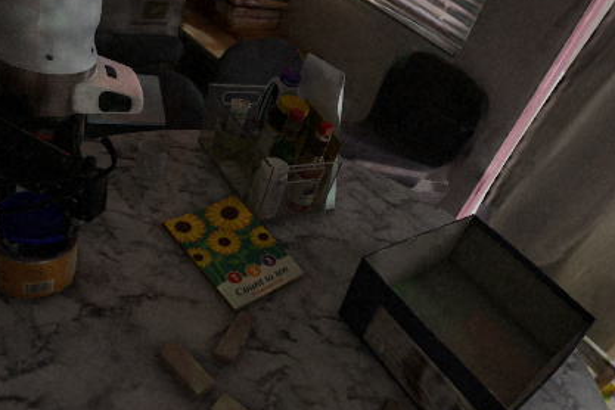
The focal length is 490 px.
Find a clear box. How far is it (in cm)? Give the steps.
Position in the image: (221, 149)
Endpoints: (206, 100), (321, 207)
Apparent size = sqrt((321 - 206)^2 + (207 - 100)^2) = 157 px
Actual size: about 28.8 cm
Distance from the camera = focal length * actual size / apparent size = 490 * 28.8 / 157 = 89.9 cm
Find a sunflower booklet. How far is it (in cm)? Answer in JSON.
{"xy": [224, 230], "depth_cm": 77.7}
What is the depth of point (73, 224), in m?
0.572
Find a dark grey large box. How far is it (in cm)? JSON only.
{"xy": [447, 353], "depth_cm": 61.3}
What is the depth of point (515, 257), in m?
0.866
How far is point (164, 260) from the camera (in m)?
0.703
